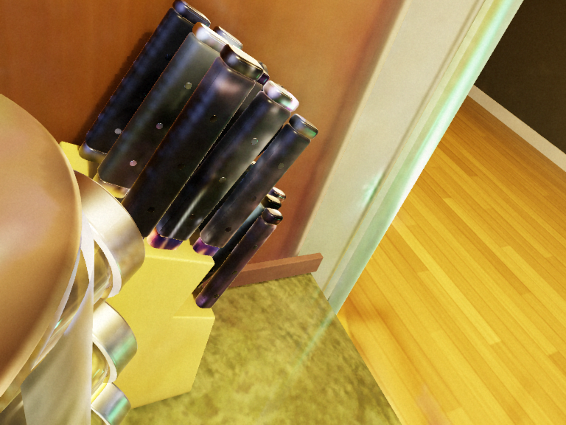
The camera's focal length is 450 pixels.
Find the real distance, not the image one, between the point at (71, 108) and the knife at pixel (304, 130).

About 16.6 centimetres.

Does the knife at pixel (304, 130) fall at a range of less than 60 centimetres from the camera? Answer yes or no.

Yes.

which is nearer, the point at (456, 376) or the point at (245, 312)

The point at (245, 312).

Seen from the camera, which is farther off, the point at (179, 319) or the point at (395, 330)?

The point at (395, 330).

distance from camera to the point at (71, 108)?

About 30.8 centimetres.

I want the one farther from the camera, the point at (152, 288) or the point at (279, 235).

The point at (279, 235).

